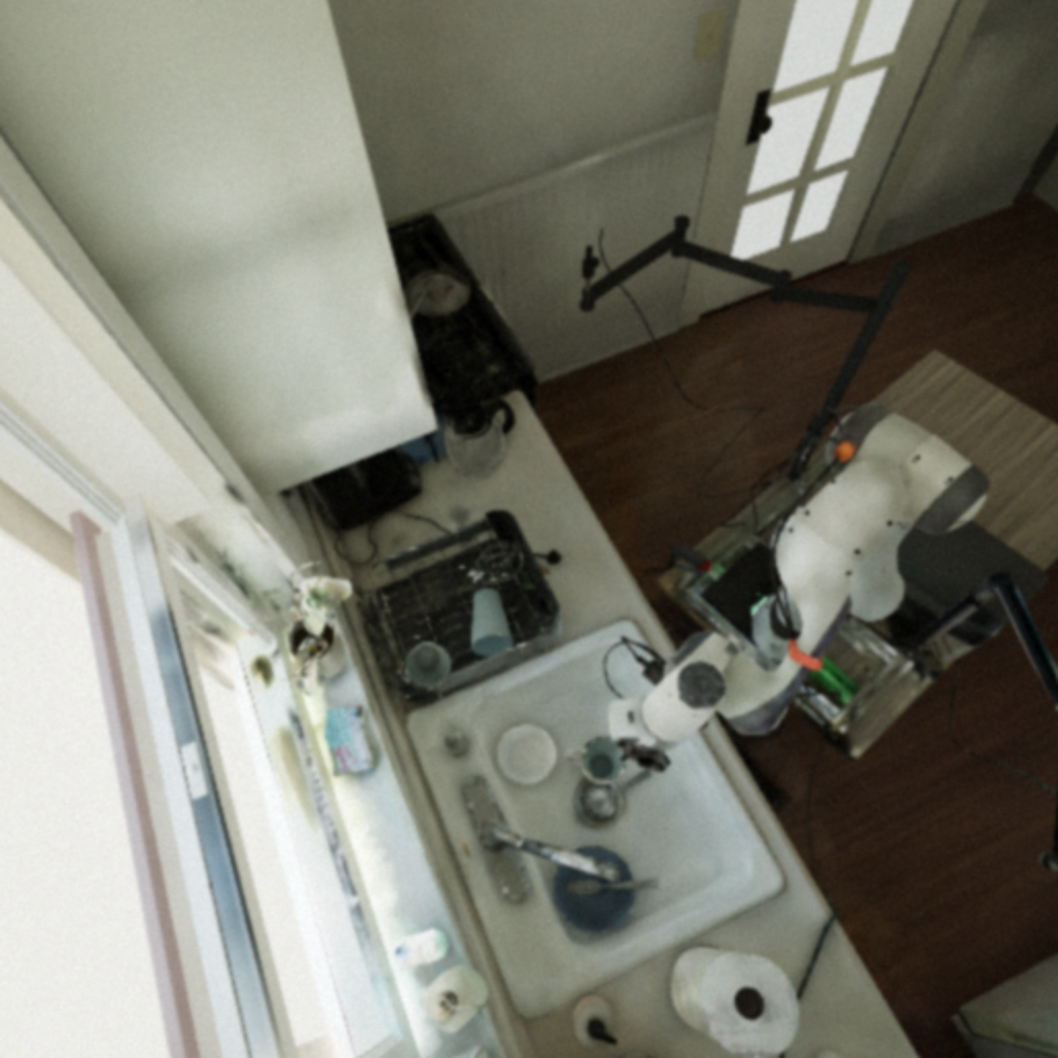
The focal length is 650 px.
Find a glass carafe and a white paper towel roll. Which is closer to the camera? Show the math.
Glass carafe: at (478, 427), depth ≈ 154.6 cm
White paper towel roll: at (770, 1030), depth ≈ 90.1 cm
Comparison: 90.1 < 154.6
Closer: white paper towel roll
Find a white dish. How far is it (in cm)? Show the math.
Pixel: (527, 748)
Edge pixels: (525, 724), (525, 784)
Apparent size = 784 − 724 = 60 px
Physical size ≈ 13.7 cm
Distance = focal length × physical size ÷ apparent size = 650 × 13.7 ÷ 60 = 148.4 cm
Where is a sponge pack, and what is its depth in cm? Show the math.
Pixel: (353, 746)
Edge pixels: (341, 700), (356, 775)
Apparent size = √((356 − 341)² + (775 − 700)²) = 76 px
Physical size ≈ 13.8 cm
Distance = focal length × physical size ÷ apparent size = 650 × 13.8 ÷ 76 = 118.0 cm
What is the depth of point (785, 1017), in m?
0.906
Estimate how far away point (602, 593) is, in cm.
150.7
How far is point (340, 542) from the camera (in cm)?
160.9
